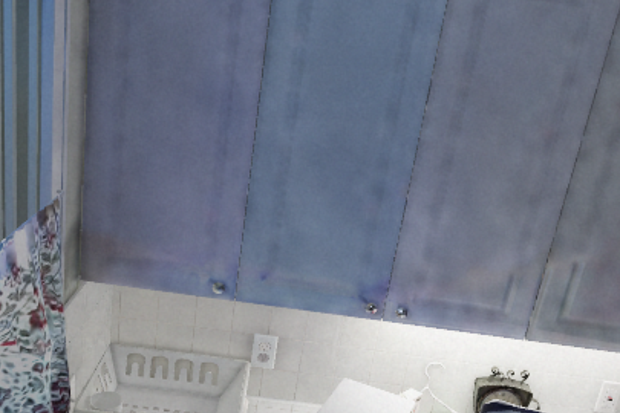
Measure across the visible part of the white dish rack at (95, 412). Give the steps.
Physical span: about 43.8 cm
Opposite edges: (82, 388), (243, 408)
Span in the image = sqrt((243 - 82)^2 + (408 - 388)^2) = 162 px
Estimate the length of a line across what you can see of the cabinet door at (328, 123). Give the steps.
Physical span: about 37.2 cm
Opposite edges: (258, 114), (419, 135)
Span in the image = sqrt((419 - 258)^2 + (135 - 114)^2) = 162 px
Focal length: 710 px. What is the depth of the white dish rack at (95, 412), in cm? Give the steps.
Depth = focal length * physical span / span in the image = 710 * 43.8 / 162 = 192.0 cm
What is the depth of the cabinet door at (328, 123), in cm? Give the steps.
Depth = focal length * physical span / span in the image = 710 * 37.2 / 162 = 163.0 cm
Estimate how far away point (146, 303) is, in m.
2.125
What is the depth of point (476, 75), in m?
1.611
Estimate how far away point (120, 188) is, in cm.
167.3
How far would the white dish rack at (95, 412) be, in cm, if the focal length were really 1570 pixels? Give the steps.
Depth = focal length * physical span / span in the image = 1570 * 43.8 / 162 = 424.5 cm
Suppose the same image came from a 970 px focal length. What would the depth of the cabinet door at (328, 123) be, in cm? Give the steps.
Depth = focal length * physical span / span in the image = 970 * 37.2 / 162 = 222.7 cm
